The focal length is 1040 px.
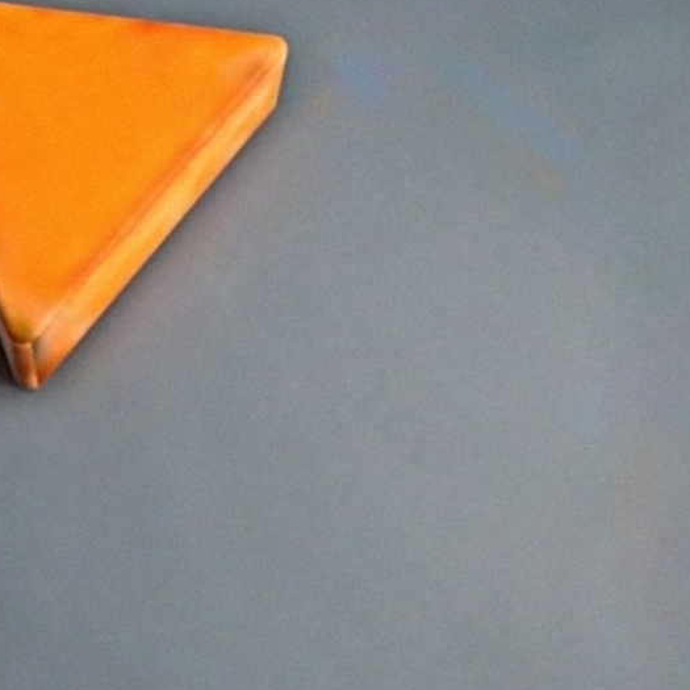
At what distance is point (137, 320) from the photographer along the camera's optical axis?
13.9 cm

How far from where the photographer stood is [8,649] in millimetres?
117

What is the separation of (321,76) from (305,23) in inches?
0.45

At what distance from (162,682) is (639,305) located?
3.33 inches

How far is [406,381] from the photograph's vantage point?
142mm

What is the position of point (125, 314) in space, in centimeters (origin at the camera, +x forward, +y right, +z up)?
(13.9, -3.0, 0.4)

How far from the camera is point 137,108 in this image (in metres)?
0.14

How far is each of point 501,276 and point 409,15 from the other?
5.1cm

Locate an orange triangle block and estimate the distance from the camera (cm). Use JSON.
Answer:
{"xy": [93, 161], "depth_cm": 13.2}

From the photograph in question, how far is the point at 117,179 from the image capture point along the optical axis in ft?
0.43

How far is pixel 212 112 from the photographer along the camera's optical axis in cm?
13.9

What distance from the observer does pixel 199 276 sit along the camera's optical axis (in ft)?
0.47

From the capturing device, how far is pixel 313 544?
0.426ft

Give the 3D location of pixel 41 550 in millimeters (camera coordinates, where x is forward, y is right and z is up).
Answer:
(123, -36, -24)
